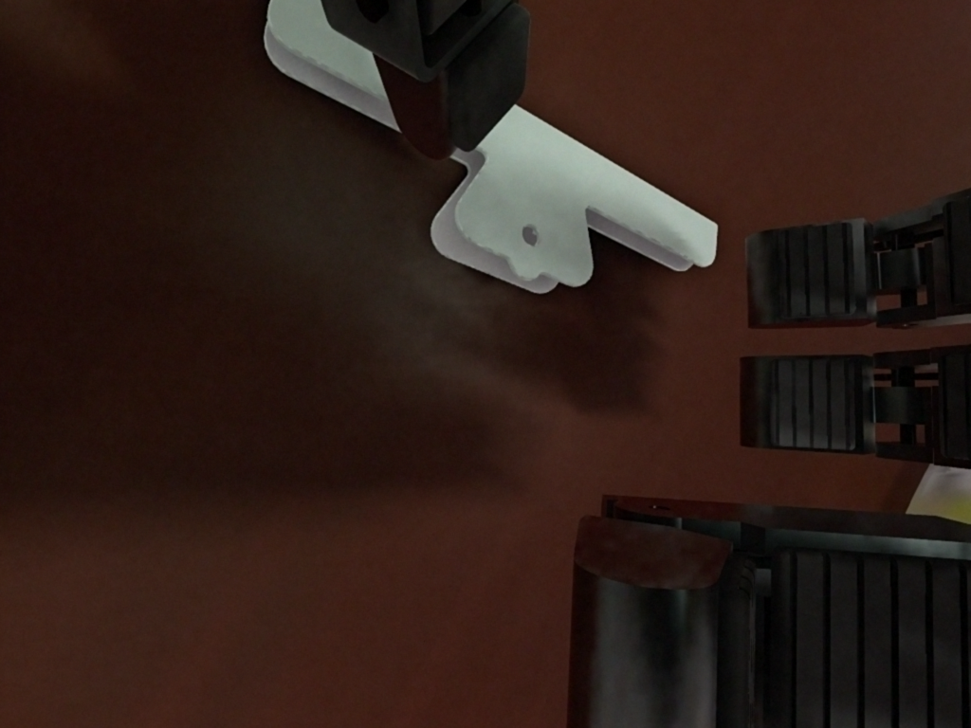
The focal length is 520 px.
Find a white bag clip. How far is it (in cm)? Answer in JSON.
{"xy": [524, 186], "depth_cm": 14.2}
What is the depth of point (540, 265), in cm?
14.1
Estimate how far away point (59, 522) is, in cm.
12.0
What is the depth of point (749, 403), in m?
0.129
